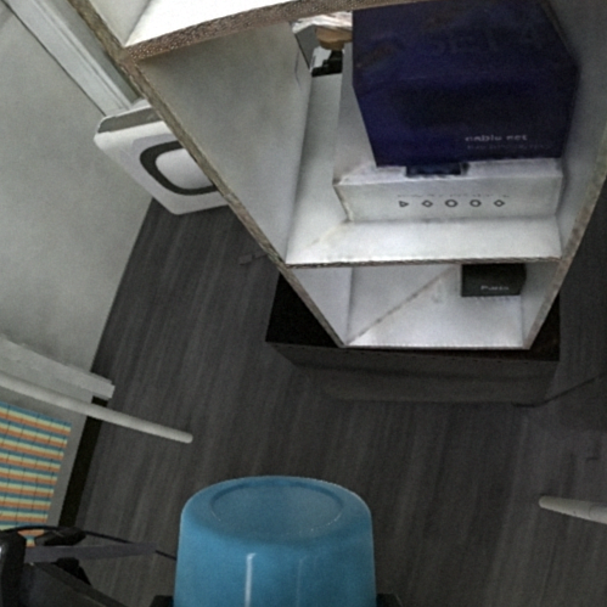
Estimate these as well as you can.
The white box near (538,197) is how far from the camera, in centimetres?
about 40.9cm

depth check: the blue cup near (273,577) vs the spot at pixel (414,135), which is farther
the spot at pixel (414,135)

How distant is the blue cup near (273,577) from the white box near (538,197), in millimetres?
about 418mm

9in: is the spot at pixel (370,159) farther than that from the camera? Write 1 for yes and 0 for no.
1

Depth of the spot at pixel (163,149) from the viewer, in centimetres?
about 139.4cm

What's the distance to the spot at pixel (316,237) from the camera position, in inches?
about 19.8in

